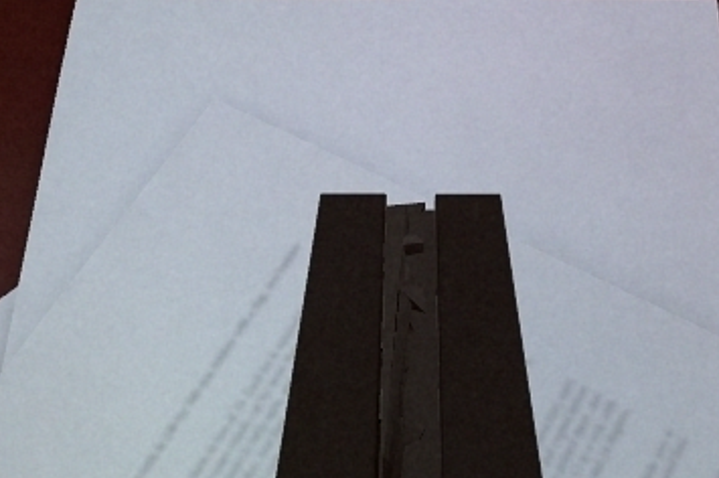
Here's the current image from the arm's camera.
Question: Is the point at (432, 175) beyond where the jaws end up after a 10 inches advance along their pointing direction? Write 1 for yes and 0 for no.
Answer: 0

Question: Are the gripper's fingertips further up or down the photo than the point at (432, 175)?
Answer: down

